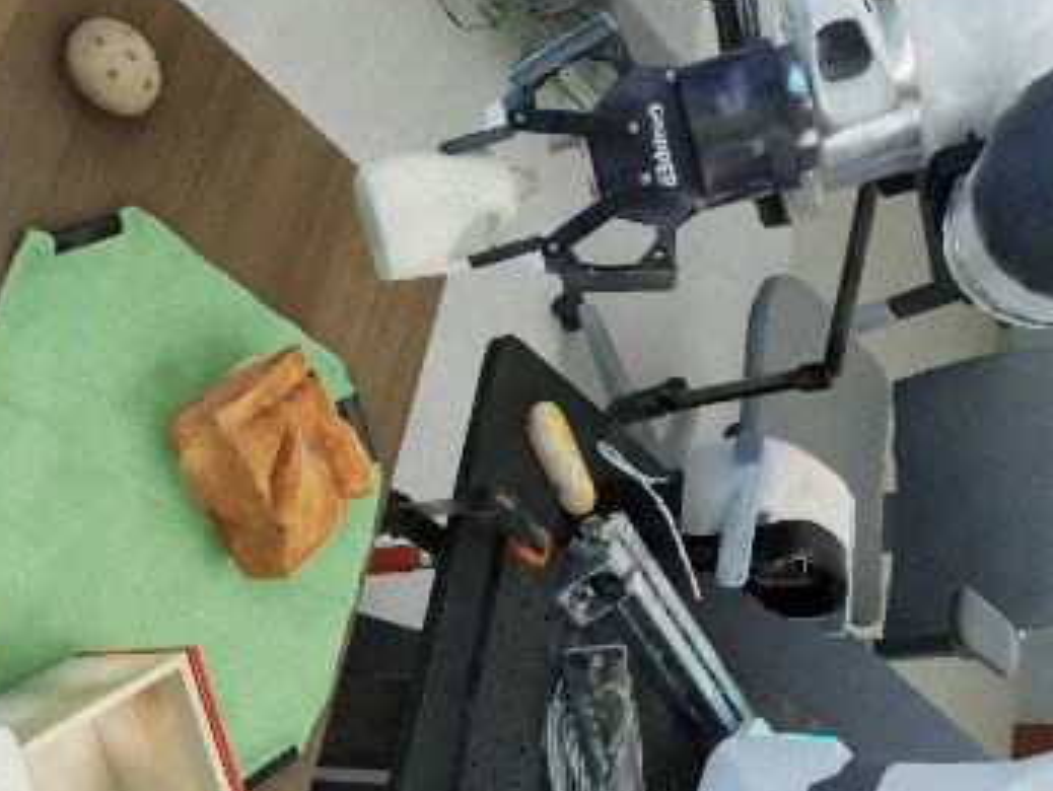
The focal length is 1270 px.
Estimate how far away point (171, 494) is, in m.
0.725
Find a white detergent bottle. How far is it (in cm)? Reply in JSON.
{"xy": [415, 226], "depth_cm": 64.1}
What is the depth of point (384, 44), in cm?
202.5
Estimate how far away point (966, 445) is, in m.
2.125
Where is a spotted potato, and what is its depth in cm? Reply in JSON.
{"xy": [129, 77], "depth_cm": 70.0}
